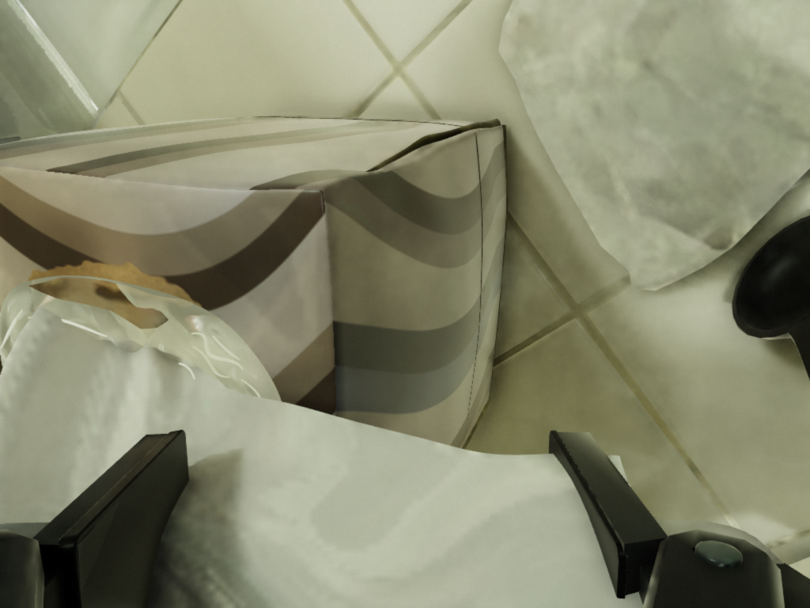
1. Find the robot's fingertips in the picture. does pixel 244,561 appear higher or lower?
lower
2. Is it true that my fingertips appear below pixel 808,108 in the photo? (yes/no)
yes
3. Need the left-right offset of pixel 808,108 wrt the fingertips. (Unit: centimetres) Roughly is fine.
right by 12 cm
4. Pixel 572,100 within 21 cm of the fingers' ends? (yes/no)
yes
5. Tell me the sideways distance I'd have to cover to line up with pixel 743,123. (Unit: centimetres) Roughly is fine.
right by 11 cm
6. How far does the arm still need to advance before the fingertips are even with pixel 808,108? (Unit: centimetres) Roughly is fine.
around 9 cm
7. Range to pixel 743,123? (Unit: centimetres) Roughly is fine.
around 20 cm
